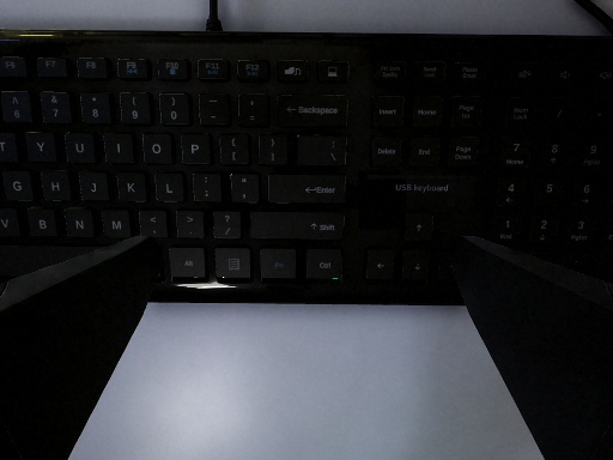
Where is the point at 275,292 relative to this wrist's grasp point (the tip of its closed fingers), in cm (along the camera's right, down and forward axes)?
(-1.7, 2.8, 9.5)

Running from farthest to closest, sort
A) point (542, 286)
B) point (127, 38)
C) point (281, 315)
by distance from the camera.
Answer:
point (281, 315)
point (127, 38)
point (542, 286)

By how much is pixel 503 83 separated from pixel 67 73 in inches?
8.19

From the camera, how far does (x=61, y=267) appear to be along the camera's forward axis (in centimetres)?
7.1

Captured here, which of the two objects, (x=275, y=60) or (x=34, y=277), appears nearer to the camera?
(x=34, y=277)

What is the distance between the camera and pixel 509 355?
75mm

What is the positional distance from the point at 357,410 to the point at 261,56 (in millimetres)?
201

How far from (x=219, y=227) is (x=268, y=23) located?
4.40 inches

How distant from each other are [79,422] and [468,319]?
195 millimetres

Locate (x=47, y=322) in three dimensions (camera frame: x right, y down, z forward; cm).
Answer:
(-4.4, 1.6, 6.0)

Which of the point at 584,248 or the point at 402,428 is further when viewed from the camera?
the point at 402,428

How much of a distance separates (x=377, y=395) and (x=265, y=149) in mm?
156

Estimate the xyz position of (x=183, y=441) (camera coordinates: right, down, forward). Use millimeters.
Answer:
(-74, 127, 213)

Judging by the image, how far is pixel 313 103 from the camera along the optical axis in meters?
0.17

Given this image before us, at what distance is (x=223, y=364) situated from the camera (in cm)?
20.8

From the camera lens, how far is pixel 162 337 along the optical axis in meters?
0.21

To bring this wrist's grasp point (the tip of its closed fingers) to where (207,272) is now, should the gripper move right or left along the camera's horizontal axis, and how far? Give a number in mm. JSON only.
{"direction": "left", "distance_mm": 53}

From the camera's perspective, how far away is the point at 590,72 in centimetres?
16.8

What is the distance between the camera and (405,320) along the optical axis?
206 mm

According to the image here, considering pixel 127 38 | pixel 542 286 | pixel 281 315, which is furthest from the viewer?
pixel 281 315

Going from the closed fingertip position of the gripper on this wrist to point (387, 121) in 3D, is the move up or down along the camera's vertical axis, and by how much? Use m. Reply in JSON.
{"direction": "up", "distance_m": 0.059}

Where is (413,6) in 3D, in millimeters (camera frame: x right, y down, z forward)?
(57, -119, 189)

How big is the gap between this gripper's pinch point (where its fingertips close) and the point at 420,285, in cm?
11.4

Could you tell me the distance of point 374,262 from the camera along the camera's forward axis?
0.19 m

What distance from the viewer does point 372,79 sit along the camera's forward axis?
172 millimetres

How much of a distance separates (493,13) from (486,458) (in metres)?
0.25

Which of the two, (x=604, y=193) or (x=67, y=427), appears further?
(x=604, y=193)
